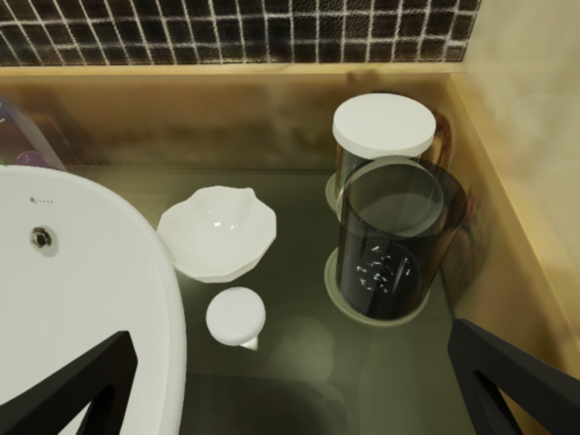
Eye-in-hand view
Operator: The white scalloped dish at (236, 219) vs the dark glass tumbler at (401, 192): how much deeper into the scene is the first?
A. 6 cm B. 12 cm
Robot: A.
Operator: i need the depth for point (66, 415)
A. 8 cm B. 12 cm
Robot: A.
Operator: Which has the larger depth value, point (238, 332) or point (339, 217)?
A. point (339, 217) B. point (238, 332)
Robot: A.
